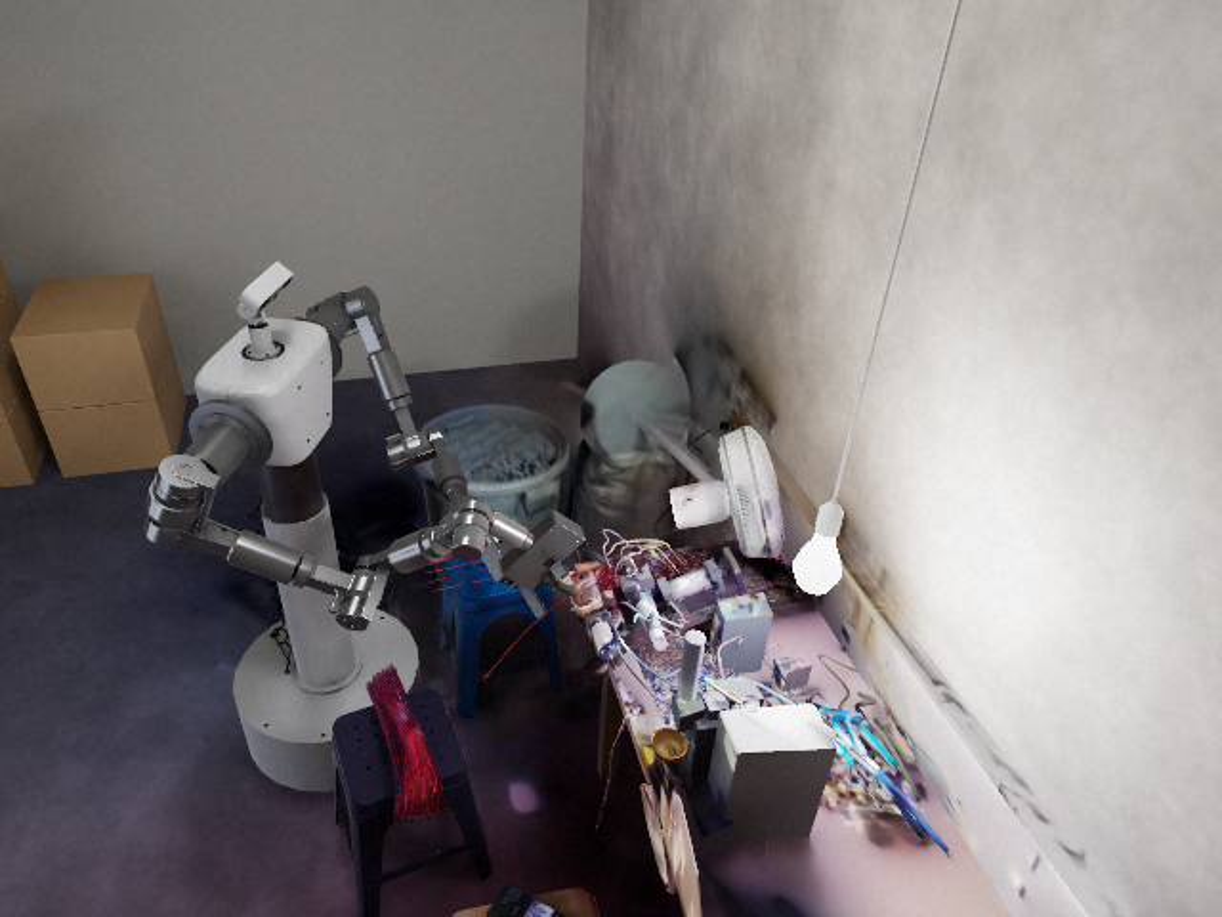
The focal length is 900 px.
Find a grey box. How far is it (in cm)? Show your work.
Position in the image: (755, 623)
Opposite edges: (712, 626), (767, 636)
Size in the image = sqrt((767 - 712)^2 + (636 - 626)^2) = 56 px
Physical size ≈ 12.4 cm
Depth = focal length * physical size / size in the image = 900 * 12.4 / 56 = 199.3 cm
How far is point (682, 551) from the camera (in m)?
2.34
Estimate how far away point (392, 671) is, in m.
2.33
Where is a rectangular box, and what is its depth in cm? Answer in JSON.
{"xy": [768, 761], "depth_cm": 156.2}
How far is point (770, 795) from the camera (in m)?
1.62
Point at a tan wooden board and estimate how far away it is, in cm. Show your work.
Position in the image: (562, 904)
Opposite edges: (542, 902), (591, 902)
Size in the image = 591 - 542 = 49 px
Physical size ≈ 10.2 cm
Depth = focal length * physical size / size in the image = 900 * 10.2 / 49 = 187.3 cm
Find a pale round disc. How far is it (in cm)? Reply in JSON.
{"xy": [631, 398], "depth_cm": 298.9}
